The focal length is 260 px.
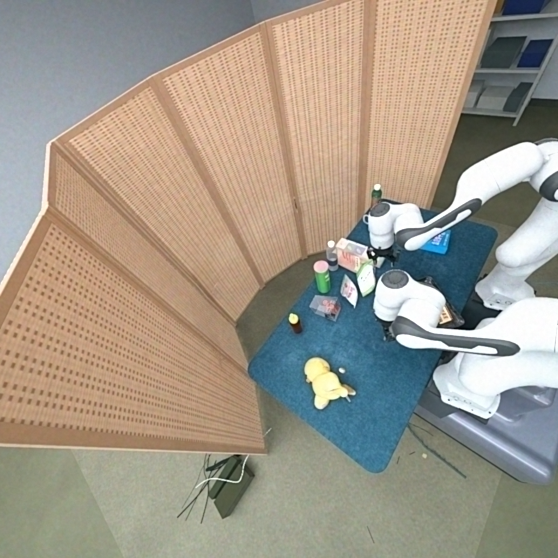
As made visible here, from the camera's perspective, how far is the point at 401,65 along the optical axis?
129.3cm

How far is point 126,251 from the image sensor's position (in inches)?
37.76

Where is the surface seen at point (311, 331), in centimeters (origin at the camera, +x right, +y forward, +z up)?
(16.7, 132.2, -27.1)

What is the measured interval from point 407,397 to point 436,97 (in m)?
1.48

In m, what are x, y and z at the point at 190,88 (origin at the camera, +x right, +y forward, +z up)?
(-0.410, 1.196, 0.890)

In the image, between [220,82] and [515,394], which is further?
[220,82]

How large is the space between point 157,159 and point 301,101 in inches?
34.32

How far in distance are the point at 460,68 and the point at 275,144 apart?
97.4 cm

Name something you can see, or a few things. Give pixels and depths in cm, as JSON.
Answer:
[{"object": "clear plastic box", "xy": [327, 304], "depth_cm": 130.4}, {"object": "yellow plush animal", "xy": [320, 377], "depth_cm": 109.2}, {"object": "dark rectangular block", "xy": [229, 503], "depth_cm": 151.3}]

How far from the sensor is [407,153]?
1.61 meters

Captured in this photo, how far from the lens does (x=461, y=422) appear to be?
125.0cm

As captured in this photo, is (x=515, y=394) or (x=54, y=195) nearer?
(x=54, y=195)

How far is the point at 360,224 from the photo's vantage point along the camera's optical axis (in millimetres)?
1655

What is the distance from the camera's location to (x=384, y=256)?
1.11 meters

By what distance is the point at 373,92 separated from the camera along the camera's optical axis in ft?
4.73

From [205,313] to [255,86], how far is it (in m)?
1.31

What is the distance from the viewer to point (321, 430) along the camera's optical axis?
1068 millimetres

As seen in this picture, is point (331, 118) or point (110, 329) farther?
point (331, 118)
